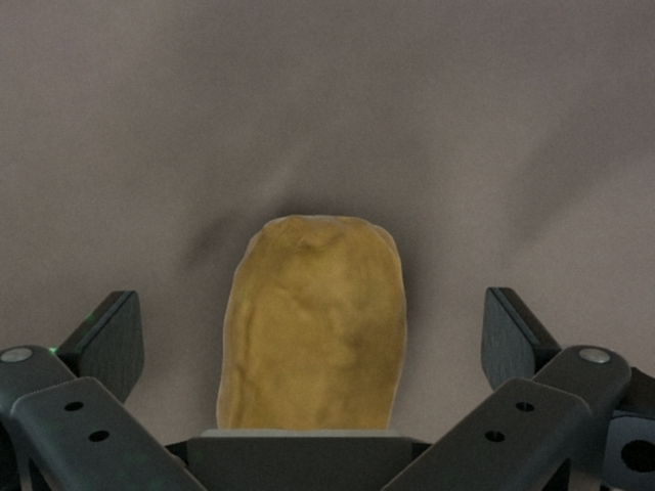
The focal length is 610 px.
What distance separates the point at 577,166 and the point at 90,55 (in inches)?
5.54

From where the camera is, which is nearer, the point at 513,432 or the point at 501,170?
the point at 513,432

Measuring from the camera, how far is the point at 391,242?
15.4 cm

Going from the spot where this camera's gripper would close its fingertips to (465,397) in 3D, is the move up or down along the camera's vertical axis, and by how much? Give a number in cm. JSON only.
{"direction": "down", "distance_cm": 3.0}

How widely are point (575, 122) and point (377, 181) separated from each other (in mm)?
58

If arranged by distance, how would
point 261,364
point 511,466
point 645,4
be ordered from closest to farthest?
point 511,466
point 261,364
point 645,4

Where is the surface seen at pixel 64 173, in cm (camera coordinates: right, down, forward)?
(-7.5, -2.1, 17.6)

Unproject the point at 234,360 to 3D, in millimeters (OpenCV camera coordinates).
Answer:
(-22, 28, 148)

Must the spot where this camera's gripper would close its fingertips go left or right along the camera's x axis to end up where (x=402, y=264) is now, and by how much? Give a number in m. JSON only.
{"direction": "right", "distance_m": 0.026}

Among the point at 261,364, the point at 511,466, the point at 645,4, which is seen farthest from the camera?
the point at 645,4

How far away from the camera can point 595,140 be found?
0.174 metres

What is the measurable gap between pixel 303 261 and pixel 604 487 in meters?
0.074

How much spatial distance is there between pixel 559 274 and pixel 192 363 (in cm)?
11.1

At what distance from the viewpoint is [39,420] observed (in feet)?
0.260

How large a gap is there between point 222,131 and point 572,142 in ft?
0.326

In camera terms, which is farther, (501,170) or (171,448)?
(501,170)

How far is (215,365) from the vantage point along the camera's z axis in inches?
7.24

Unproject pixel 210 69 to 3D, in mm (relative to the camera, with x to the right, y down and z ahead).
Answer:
(-33, -49, 172)

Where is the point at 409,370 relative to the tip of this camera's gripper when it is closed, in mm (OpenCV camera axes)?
(28, 21, 20)

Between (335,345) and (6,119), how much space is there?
0.115 m

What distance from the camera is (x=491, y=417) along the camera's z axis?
8.0 cm

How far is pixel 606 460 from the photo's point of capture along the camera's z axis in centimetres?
10.3

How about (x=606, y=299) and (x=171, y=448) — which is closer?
(x=171, y=448)

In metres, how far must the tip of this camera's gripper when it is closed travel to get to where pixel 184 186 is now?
0.051

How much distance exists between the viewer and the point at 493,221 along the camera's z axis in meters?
0.178

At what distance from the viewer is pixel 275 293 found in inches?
5.54

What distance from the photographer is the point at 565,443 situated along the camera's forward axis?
0.258ft
